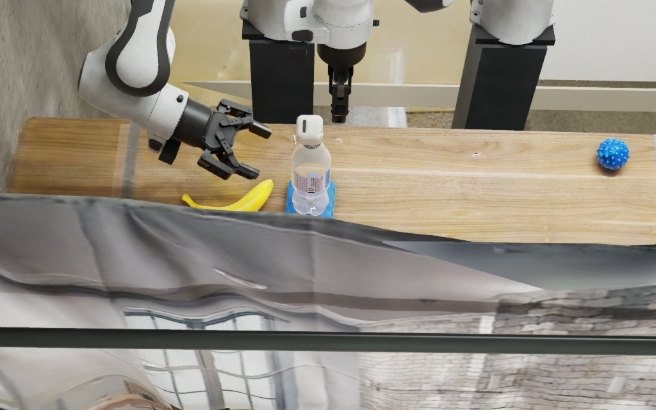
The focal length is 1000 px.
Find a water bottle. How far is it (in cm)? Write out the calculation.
Pixel: (306, 199)
Endpoints: (291, 178), (329, 178)
Size in the image = 329 - 291 = 38 px
Actual size ≈ 6.8 cm
Depth = focal length × actual size / size in the image = 1000 × 6.8 / 38 = 178.9 cm
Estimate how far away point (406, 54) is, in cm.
305.2
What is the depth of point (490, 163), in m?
1.952
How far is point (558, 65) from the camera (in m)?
3.207
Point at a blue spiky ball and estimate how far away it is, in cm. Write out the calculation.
Pixel: (614, 159)
Endpoints: (597, 153), (628, 153)
Size in the image = 628 - 597 = 31 px
Actual size ≈ 5.8 cm
Depth = focal length × actual size / size in the image = 1000 × 5.8 / 31 = 187.1 cm
